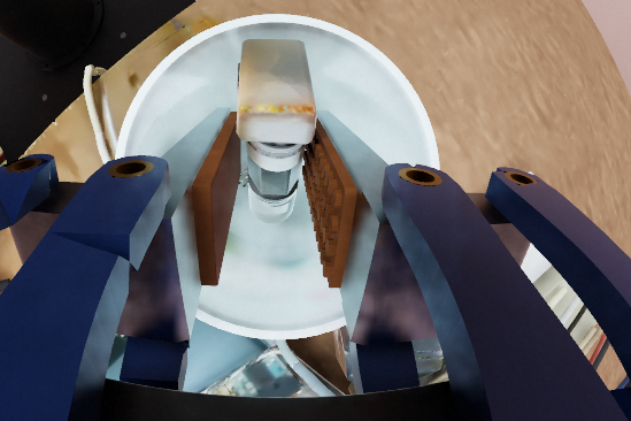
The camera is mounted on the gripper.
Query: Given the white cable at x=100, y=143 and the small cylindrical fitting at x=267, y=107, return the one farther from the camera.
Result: the white cable
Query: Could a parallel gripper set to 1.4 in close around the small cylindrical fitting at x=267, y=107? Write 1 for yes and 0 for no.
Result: 1
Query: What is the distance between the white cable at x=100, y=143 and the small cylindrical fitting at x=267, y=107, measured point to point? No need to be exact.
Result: approx. 13 cm
